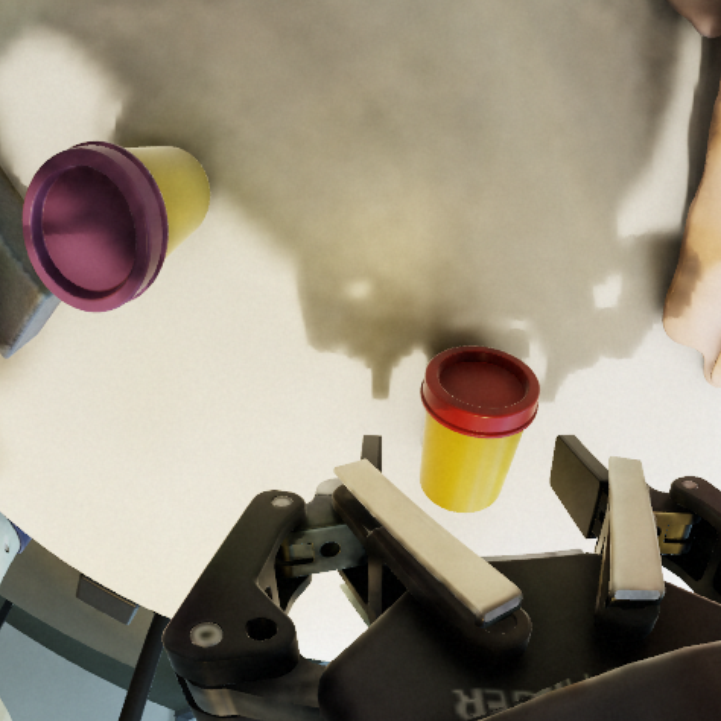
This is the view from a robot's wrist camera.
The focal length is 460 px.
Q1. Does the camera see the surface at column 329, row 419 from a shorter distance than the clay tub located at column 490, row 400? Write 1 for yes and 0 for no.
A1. 0

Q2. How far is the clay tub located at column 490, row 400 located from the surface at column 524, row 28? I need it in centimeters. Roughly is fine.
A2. 13 centimeters

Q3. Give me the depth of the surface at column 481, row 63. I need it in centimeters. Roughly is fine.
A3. 13 centimeters

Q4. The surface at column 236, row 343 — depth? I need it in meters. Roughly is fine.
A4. 0.19 meters

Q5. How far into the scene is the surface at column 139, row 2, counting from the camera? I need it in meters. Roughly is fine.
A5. 0.12 meters

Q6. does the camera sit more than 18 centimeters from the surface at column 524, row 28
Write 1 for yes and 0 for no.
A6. 0

